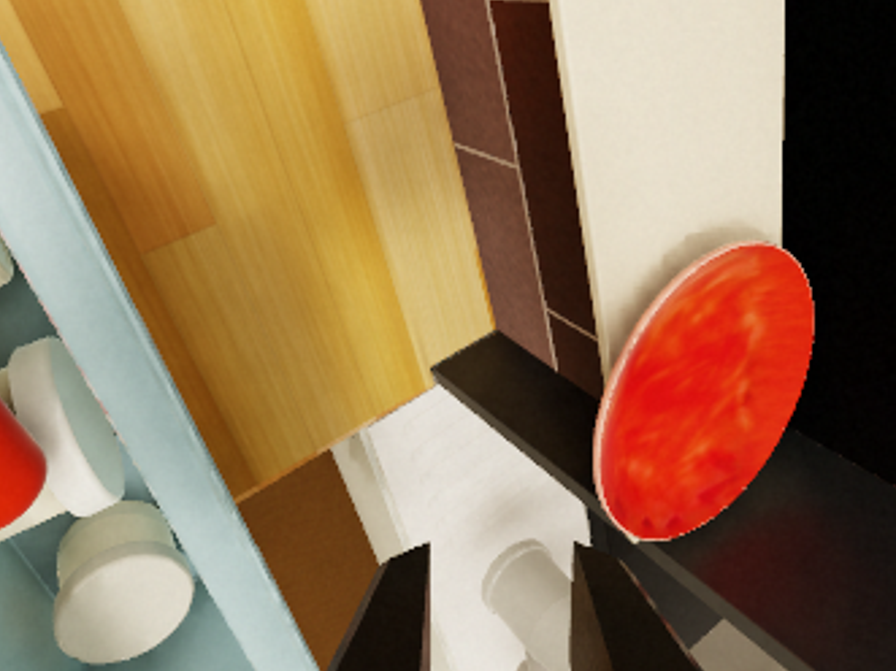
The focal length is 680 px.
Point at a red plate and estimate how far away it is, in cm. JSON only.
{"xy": [718, 358], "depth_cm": 21.4}
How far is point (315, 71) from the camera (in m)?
0.26
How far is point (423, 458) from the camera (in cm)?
35.1
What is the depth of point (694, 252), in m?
0.20
